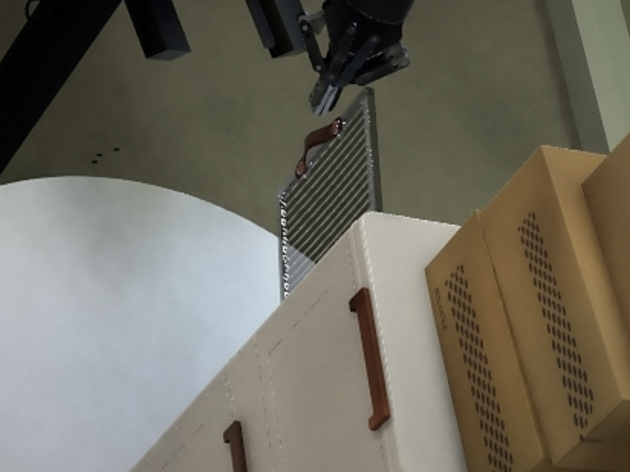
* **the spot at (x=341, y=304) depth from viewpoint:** 2.21 metres
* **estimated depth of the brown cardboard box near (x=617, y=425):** 1.96 metres
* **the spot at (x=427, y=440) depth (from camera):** 2.10 metres
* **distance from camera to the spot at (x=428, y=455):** 2.10 metres
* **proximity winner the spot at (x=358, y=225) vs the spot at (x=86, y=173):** the spot at (x=358, y=225)
